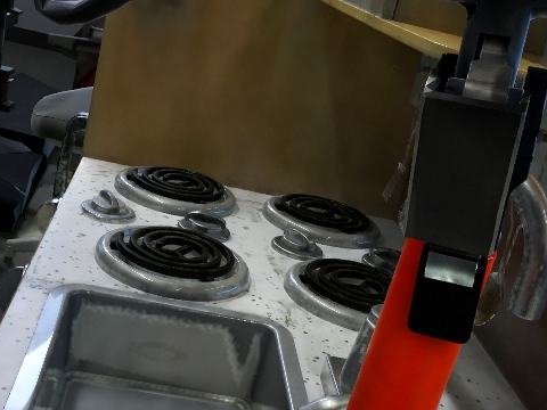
In this picture, how far from the camera is the hob knob @ 292,242 in cm?
=> 81.8 centimetres
In this picture, how far from the camera is the stove knob @ 112,207 in cm?
=> 78.2 centimetres
In this picture, how far from the camera is the spot at 530,321 in cm?
=> 64.4 centimetres
In this picture, how far from the camera is the faucet @ 523,198 in cm?
=> 45.0 centimetres
In this picture, how far from the camera is the spot at 446,5 in cm?
=> 63.7 centimetres
